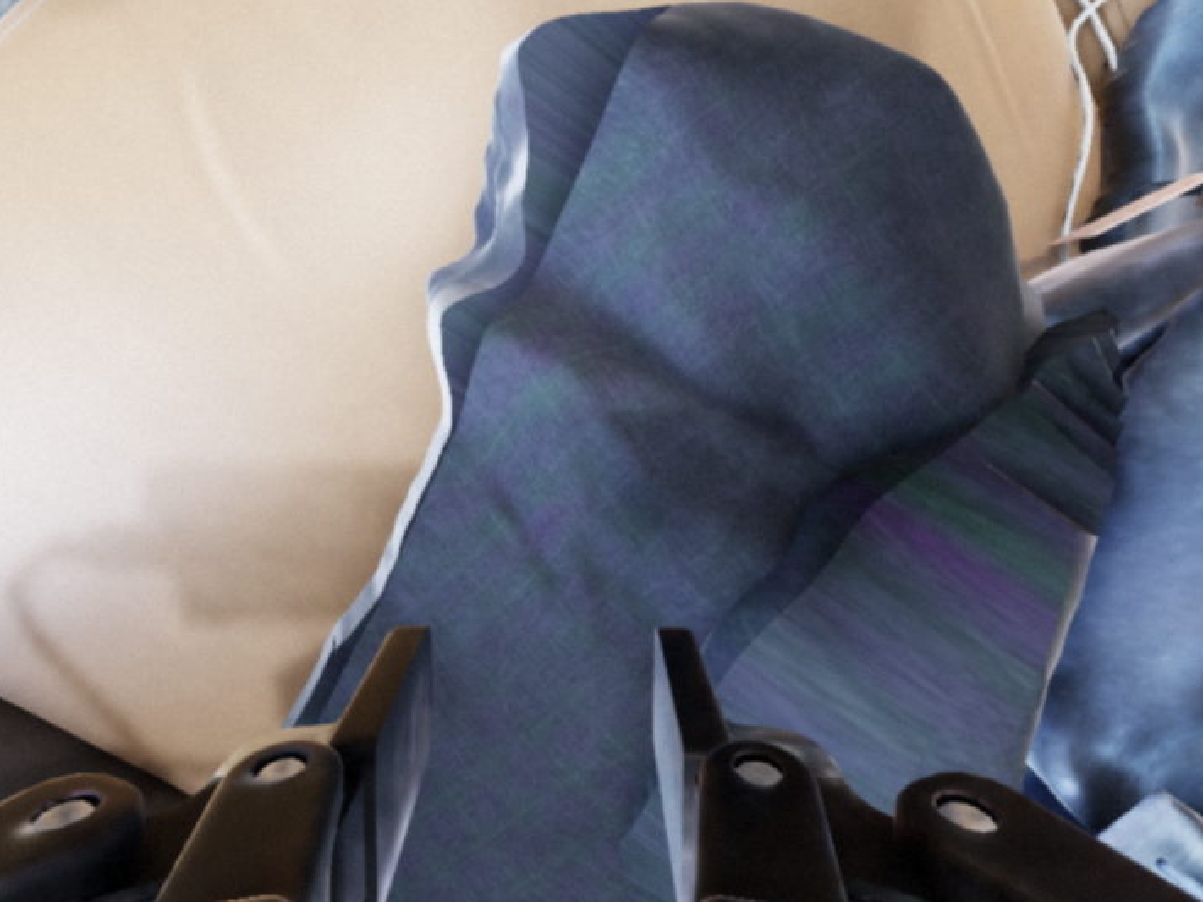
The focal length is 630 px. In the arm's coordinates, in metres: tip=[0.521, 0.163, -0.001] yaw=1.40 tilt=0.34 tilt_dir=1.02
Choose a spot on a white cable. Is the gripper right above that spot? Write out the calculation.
White cable: at (1085, 146)
Where the gripper would land: (500, 586)
Gap right in the picture ≈ 0.316 m
Gap up in the picture ≈ 0.137 m
Picture right, in the arm's axes = (cos(yaw), sin(yaw)) = (cos(1.40), sin(1.40)) = (0.170, 0.985)
Picture up, in the arm's axes = (-sin(yaw), cos(yaw)) = (-0.985, 0.170)
Move = gap right · picture right + gap up · picture up = 0.316 · (0.170, 0.985) + 0.137 · (-0.985, 0.170) = (-0.081, 0.335) m
Goal = tip + move = (0.521, 0.163) + (-0.081, 0.335) = (0.440, 0.498) m
Length of the move = √((-0.081)² + 0.335²) = 0.345 m
Lined up (within 0.02 m)? 0.345 ≥ 0.02, so no
